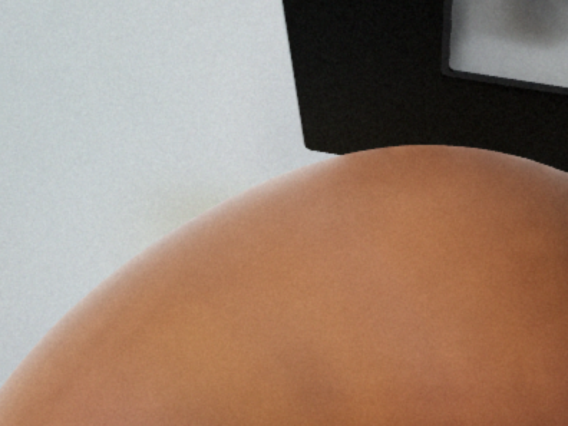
Q: Can you tell me whether the surface at x=202, y=233 or the surface at x=287, y=16 is closer to the camera?
A: surface at x=202, y=233
Q: How far back from the lens is the surface at x=441, y=106, in centimetres?
A: 16.6
Q: How far does the surface at x=185, y=372 lie from the point of view of this shot, in centimetres?
A: 6.5
Q: distance camera the surface at x=534, y=85
I need it in centimetres.
A: 15.5
